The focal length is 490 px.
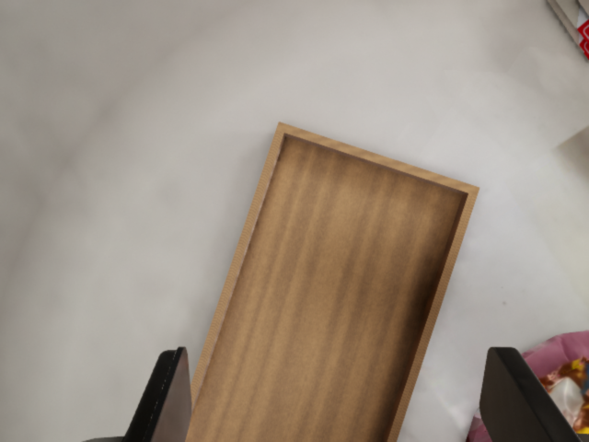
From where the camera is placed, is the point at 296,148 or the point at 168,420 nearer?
the point at 168,420

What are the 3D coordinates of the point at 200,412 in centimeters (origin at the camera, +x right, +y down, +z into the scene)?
(-8.8, 17.8, 45.7)

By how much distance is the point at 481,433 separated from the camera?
1.469ft

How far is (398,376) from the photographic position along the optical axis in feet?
1.49

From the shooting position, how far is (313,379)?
0.46m

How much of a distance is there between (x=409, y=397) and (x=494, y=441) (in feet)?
1.12

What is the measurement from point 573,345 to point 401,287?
0.17 metres

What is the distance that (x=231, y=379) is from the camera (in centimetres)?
45.7

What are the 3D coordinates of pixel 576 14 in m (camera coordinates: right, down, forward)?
(0.260, -0.190, 0.453)

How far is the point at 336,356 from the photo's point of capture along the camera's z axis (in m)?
0.46

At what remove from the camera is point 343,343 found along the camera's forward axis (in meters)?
0.46

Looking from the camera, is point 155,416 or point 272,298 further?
point 272,298

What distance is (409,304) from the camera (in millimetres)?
455

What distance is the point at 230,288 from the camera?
0.44m

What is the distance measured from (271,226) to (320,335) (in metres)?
0.11

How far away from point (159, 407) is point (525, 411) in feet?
0.24
